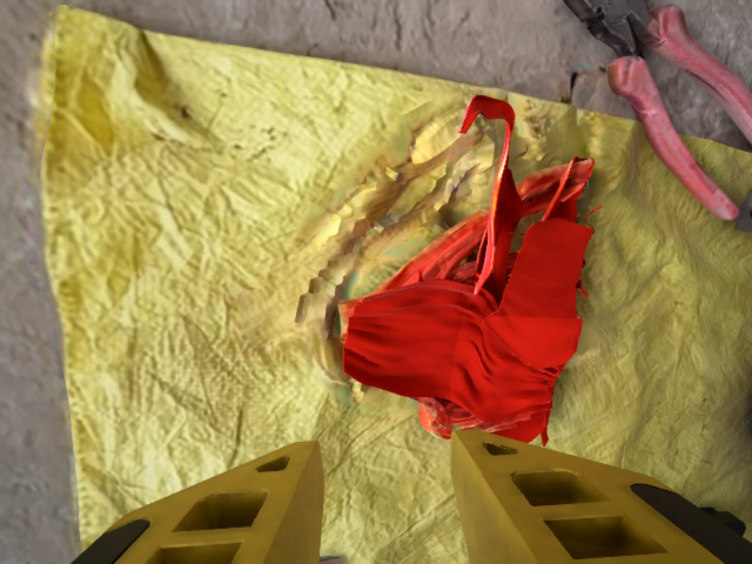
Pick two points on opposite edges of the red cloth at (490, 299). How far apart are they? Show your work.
True span ≈ 14.9 cm
Endpoints: (419, 407), (584, 157)
Span in pixels = √((584 − 419)² + (407 − 157)²) = 300 px
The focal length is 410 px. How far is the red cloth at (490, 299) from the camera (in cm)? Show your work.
Depth = focal length × true span ÷ span in pixels = 410 × 14.9 ÷ 300 = 20.4 cm
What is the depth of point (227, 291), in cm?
18.2
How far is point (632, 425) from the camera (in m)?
0.266
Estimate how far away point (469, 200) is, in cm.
21.4
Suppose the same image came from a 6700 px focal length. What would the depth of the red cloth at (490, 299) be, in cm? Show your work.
Depth = focal length × true span ÷ span in pixels = 6700 × 14.9 ÷ 300 = 332.8 cm
